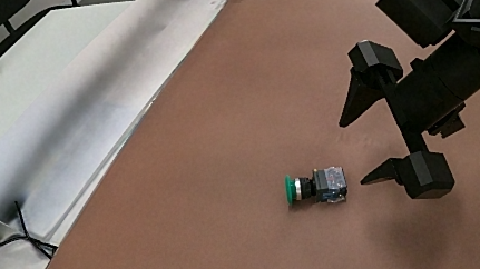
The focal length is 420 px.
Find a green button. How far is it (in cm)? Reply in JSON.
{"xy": [321, 186], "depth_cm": 52.0}
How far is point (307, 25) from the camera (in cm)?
82.8
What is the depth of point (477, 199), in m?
0.48
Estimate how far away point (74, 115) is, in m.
0.81
